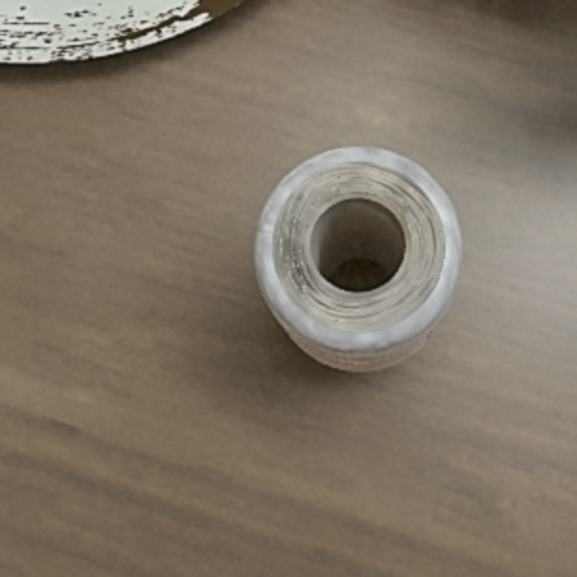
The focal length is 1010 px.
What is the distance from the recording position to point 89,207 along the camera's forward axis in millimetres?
341

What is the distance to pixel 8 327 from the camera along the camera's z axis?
0.339 m

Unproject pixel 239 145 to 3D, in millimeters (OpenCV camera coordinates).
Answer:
(-17, -49, 340)

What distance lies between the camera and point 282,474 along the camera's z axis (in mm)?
327

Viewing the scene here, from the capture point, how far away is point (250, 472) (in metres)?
0.328

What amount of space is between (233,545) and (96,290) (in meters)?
0.093

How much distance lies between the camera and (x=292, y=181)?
235mm

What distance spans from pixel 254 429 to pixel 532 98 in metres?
0.143

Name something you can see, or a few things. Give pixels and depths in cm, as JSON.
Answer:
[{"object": "white thread spool", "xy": [374, 183], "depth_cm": 23.3}]

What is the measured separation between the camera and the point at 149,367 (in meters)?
0.334

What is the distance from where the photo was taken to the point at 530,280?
32.8cm

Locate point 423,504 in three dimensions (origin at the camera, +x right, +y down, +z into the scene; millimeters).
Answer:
(42, 67, 323)

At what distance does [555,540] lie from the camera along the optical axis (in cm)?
31.9
